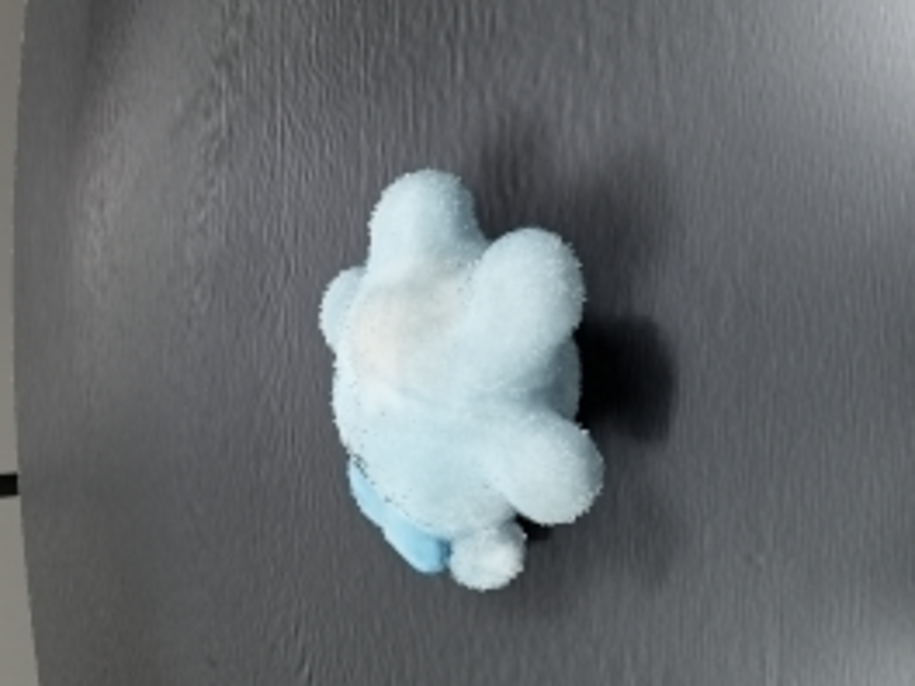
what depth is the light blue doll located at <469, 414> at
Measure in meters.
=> 0.209
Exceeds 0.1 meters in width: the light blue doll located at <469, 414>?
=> nope
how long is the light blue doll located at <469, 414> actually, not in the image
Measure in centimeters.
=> 9.6
